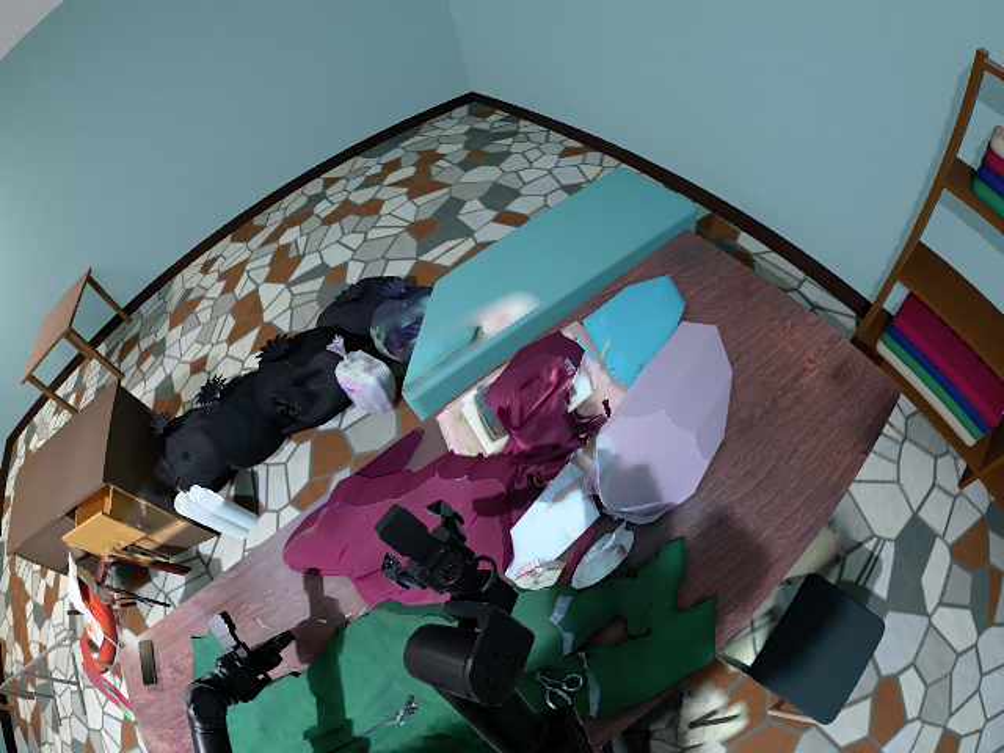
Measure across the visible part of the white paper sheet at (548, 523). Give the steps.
True span: about 21.7 cm
Edge pixels: (509, 563), (581, 491)
Span in the image = sqrt((581 - 509)^2 + (563 - 491)^2) = 102 px
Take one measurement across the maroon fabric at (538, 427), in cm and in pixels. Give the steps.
True span: about 26.6 cm
Edge pixels: (491, 384), (572, 457)
Span in the image = sqrt((572 - 491)^2 + (457 - 384)^2) = 109 px
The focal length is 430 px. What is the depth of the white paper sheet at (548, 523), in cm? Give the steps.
Distance from the camera = focal length * true span / span in the image = 430 * 21.7 / 102 = 91.5 cm
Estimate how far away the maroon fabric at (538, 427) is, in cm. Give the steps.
Distance from the camera = focal length * true span / span in the image = 430 * 26.6 / 109 = 104.9 cm
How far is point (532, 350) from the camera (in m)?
1.105
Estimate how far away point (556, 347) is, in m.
1.093
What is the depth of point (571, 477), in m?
0.910
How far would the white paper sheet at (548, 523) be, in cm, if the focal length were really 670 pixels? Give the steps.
Distance from the camera = focal length * true span / span in the image = 670 * 21.7 / 102 = 142.5 cm
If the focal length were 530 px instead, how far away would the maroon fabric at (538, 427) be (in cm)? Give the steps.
Distance from the camera = focal length * true span / span in the image = 530 * 26.6 / 109 = 129.3 cm
